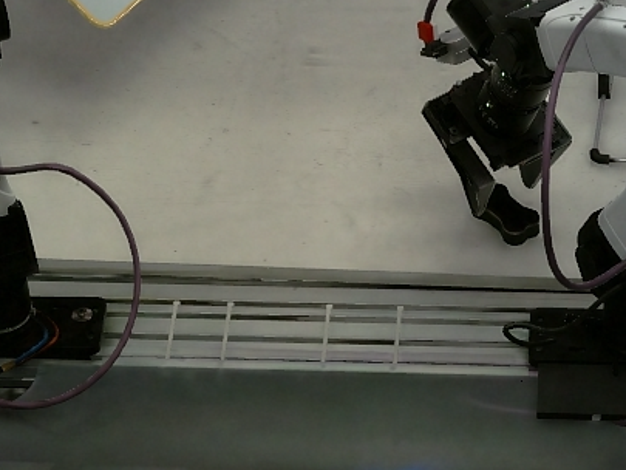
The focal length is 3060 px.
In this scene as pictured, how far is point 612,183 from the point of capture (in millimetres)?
3086

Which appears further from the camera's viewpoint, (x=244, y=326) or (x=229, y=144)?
(x=229, y=144)

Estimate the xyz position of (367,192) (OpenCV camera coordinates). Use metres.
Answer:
(0.055, -0.043, 3.090)

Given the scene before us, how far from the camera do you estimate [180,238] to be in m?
3.050

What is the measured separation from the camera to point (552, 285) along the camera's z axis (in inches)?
117.92

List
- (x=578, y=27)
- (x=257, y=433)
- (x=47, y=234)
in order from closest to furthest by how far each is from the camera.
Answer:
(x=578, y=27) < (x=257, y=433) < (x=47, y=234)

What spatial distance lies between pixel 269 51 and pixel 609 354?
58.3 cm

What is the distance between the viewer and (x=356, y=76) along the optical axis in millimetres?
3226

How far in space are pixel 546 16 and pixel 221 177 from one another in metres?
0.494

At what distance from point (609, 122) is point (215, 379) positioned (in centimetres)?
53.3

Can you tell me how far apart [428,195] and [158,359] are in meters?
0.345

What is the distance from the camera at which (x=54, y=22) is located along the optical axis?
331.3 centimetres

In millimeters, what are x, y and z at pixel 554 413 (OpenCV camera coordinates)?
(223, 165, 2842)

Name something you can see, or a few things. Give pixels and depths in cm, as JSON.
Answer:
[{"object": "whiteboard stand", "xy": [603, 84], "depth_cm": 316.9}]

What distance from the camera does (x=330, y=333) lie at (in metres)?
2.948

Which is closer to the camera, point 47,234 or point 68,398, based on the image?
point 68,398

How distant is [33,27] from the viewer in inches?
130.28

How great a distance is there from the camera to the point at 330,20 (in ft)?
10.816
